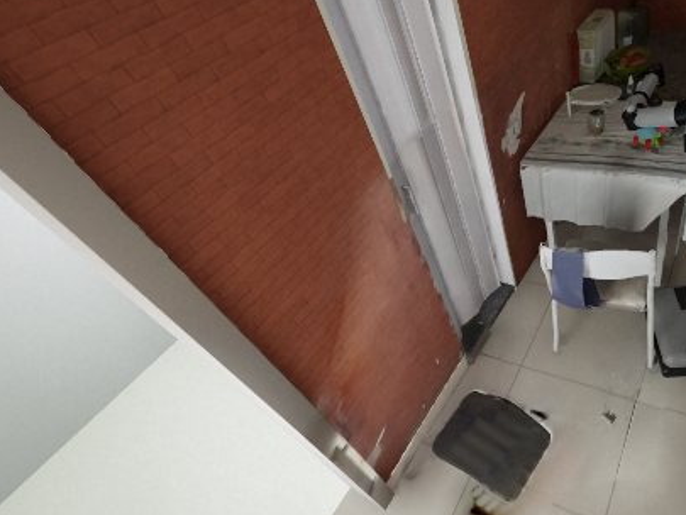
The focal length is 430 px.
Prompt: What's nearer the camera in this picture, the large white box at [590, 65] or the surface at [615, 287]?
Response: The surface at [615, 287]

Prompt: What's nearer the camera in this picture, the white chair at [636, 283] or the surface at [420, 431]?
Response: The white chair at [636, 283]

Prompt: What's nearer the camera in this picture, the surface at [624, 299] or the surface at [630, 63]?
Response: The surface at [624, 299]

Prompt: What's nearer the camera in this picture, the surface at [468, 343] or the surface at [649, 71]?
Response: The surface at [649, 71]

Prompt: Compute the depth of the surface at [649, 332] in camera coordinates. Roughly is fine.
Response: About 1.7 m

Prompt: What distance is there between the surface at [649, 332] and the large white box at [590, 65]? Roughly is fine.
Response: About 1.7 m

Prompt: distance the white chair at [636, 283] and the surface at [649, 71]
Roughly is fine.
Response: About 0.9 m

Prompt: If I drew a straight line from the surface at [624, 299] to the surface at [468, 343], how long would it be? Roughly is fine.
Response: About 0.9 m

